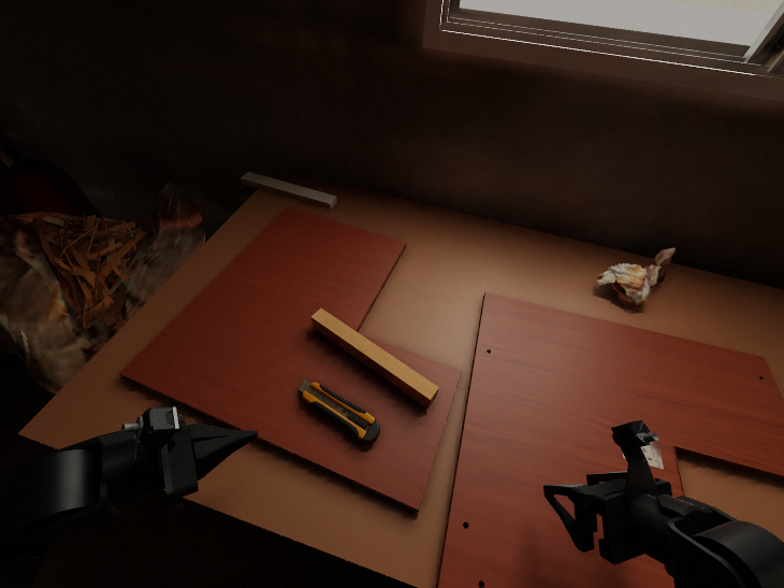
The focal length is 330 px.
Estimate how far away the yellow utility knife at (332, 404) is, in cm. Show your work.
Real size ≈ 15.7 cm
Edge pixels: (301, 383), (378, 436)
Size in the image = √((378 − 301)² + (436 − 383)²) = 93 px
Distance = focal length × real size ÷ size in the image = 330 × 15.7 ÷ 93 = 55.7 cm
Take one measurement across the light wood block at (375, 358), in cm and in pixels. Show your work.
Real size ≈ 26.4 cm
Edge pixels: (313, 314), (434, 399)
Size in the image = √((434 − 313)² + (399 − 314)²) = 148 px
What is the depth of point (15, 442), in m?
1.245
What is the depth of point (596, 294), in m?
0.748
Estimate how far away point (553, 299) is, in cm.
73.3
